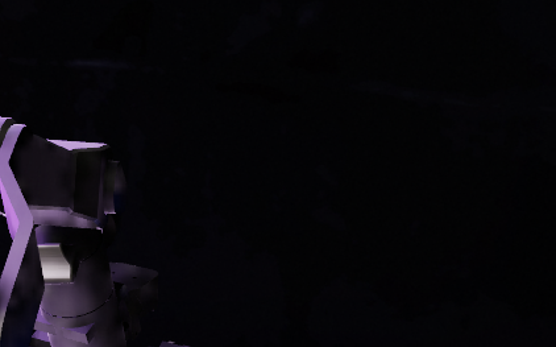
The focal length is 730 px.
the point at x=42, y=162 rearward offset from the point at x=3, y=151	7 cm.
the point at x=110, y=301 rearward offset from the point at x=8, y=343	30 cm.
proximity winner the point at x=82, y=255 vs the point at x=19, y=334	The point at x=19, y=334.
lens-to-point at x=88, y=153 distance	44 cm.
